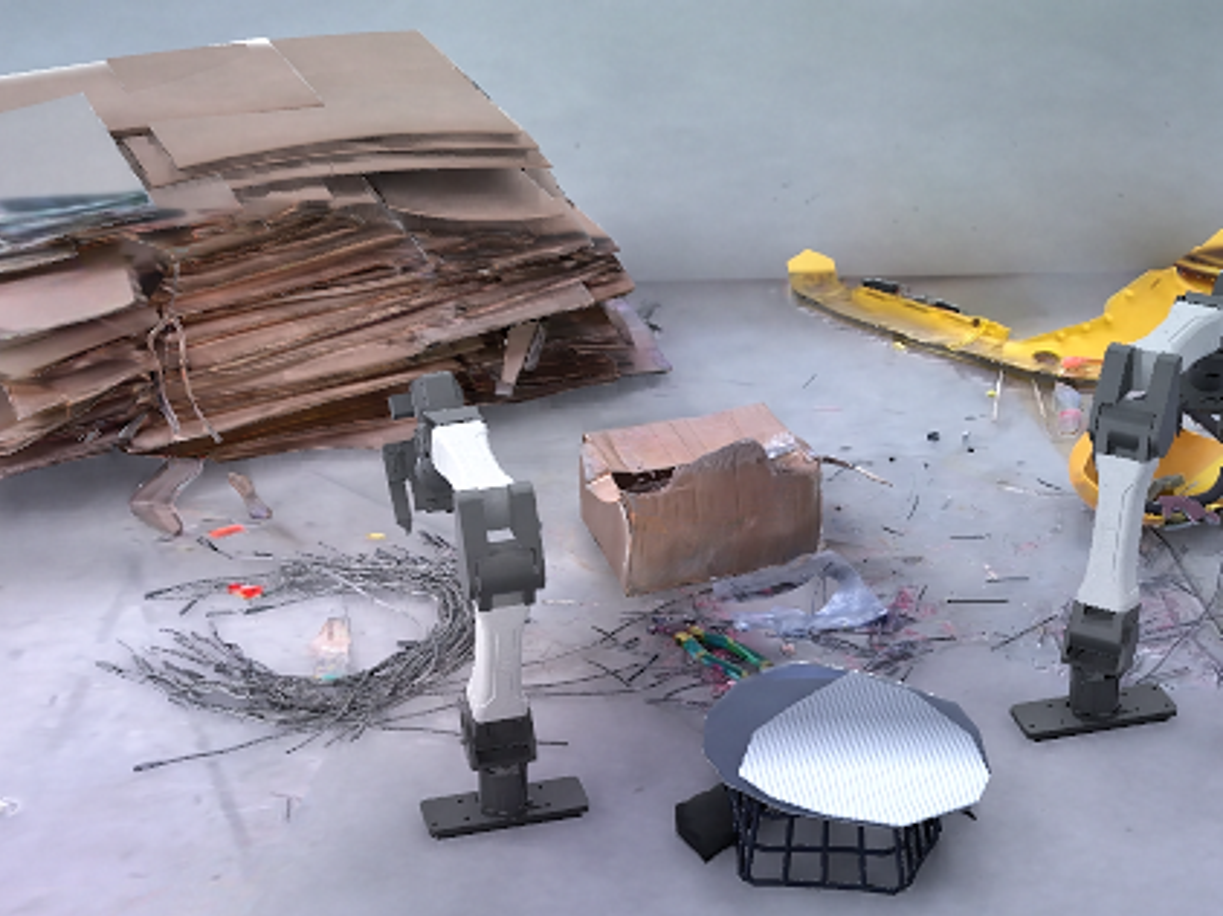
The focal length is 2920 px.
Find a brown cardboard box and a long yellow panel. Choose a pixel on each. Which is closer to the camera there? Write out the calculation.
Brown cardboard box: at (711, 514), depth ≈ 398.0 cm
Long yellow panel: at (989, 337), depth ≈ 465.8 cm
Compare the depths: 398.0 < 465.8
Closer to the camera: brown cardboard box
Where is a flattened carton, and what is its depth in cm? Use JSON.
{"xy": [375, 82], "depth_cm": 468.8}
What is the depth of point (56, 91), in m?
4.70
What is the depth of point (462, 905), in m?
3.39
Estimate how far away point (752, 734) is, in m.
3.45
